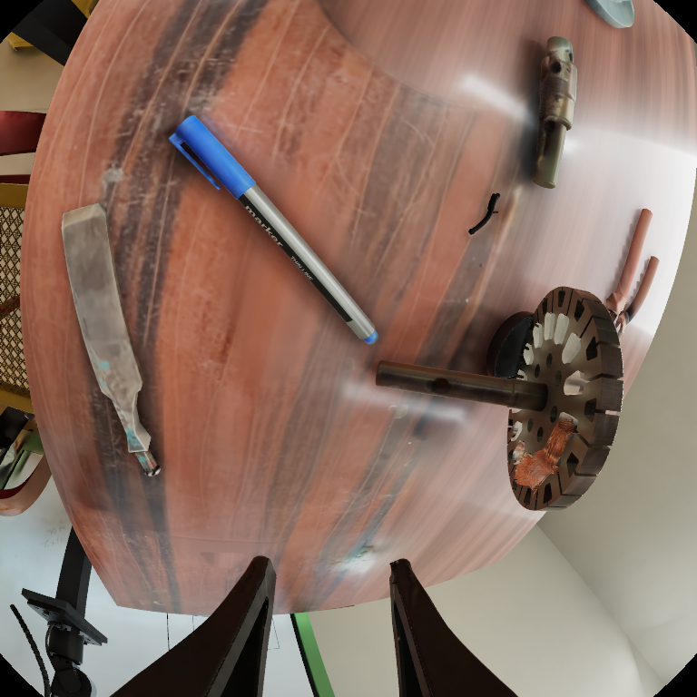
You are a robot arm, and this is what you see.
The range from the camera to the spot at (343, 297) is 150 mm.
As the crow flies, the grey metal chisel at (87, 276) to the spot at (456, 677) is 190 mm.
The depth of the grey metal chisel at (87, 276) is 111 mm.
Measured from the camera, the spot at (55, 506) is 548 mm away.
